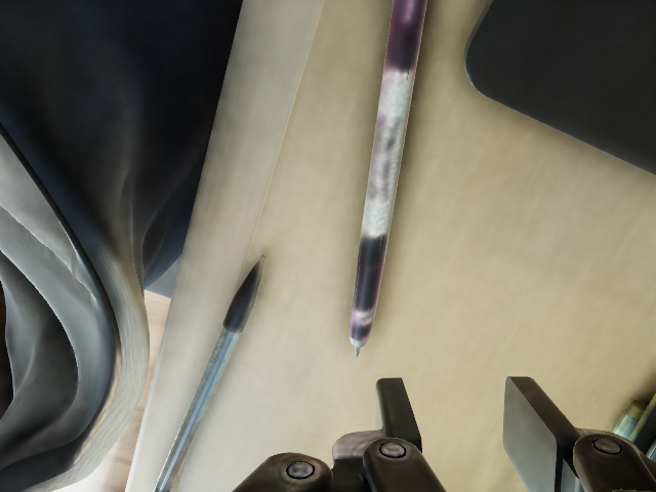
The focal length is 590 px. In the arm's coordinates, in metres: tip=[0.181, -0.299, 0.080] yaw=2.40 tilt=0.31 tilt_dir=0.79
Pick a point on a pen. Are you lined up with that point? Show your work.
Pen: pixel (180, 449)
Where the gripper would land: (418, 265)
Error right in the image ≈ -0.104 m
Error up in the image ≈ -0.091 m
Image right, in the arm's axes = (cos(yaw), sin(yaw)) = (cos(2.40), sin(2.40)) = (-0.737, 0.675)
Image up, in the arm's axes = (-sin(yaw), cos(yaw)) = (-0.675, -0.737)
Move = error right × image right + error up × image up = -0.104 × (-0.737, 0.675) + (-0.091) × (-0.675, -0.737) = (0.138, -0.003) m
Goal = tip + move = (0.181, -0.299) + (0.138, -0.003) = (0.319, -0.302) m
Distance to move = √(0.138² + (-0.003)²) = 0.138 m
Lined up (within 0.02 m)? 0.138 ≥ 0.02, so no
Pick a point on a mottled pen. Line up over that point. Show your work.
Mottled pen: pixel (401, 77)
Where the gripper would land: (418, 265)
Error right in the image ≈ -0.010 m
Error up in the image ≈ 0.075 m
Image right, in the arm's axes = (cos(yaw), sin(yaw)) = (cos(2.40), sin(2.40)) = (-0.737, 0.675)
Image up, in the arm's axes = (-sin(yaw), cos(yaw)) = (-0.675, -0.737)
Move = error right × image right + error up × image up = -0.010 × (-0.737, 0.675) + 0.075 × (-0.675, -0.737) = (-0.043, -0.062) m
Goal = tip + move = (0.181, -0.299) + (-0.043, -0.062) = (0.138, -0.361) m
Distance to move = √((-0.043)² + (-0.062)²) = 0.075 m
Lined up before the move (within 0.02 m)? 0.075 ≥ 0.02, so no
